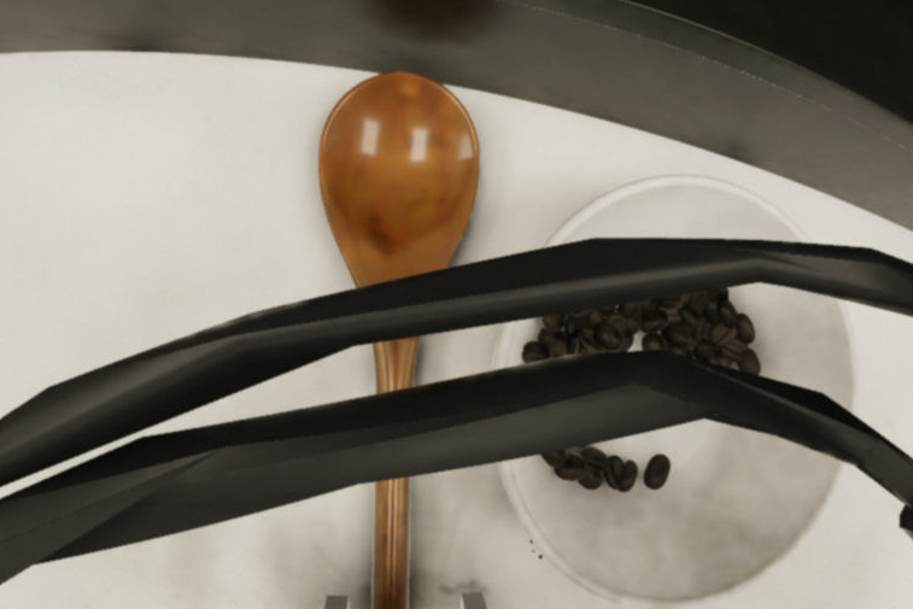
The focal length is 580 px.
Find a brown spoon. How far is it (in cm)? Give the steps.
Location: (411, 158)
Opposite edges: (320, 191), (480, 156)
Size in pixels = √((480 - 320)² + (191 - 156)²) = 164 px
True size ≈ 5.0 cm
Distance = focal length · true size / size in pixels = 580 · 5.0 / 164 = 17.7 cm
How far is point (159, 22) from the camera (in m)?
0.161
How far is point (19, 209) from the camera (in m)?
0.182
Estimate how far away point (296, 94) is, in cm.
18.5
